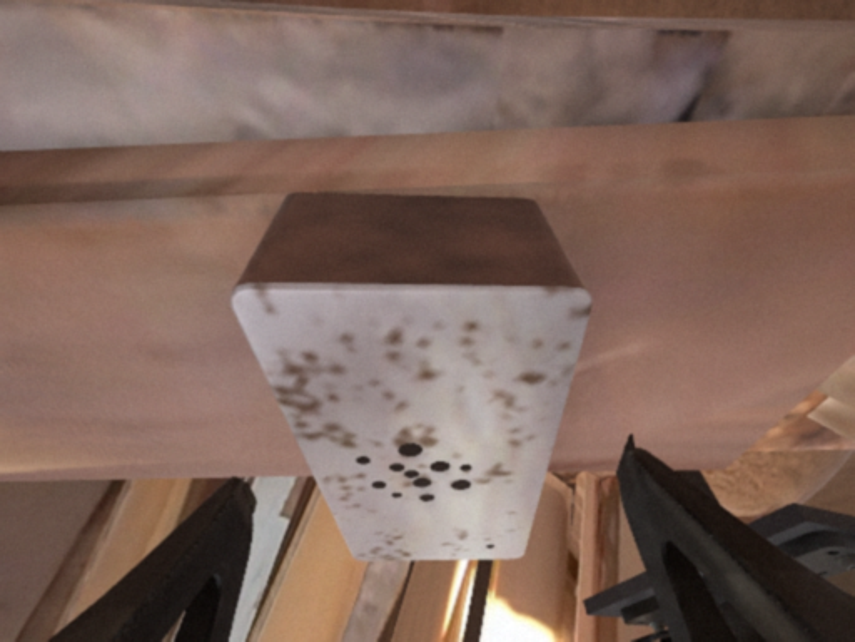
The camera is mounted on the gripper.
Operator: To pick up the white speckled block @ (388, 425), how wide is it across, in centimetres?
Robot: Best guess: 6.0 centimetres.
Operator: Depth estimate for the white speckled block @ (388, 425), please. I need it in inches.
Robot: Maybe 3.4 inches.
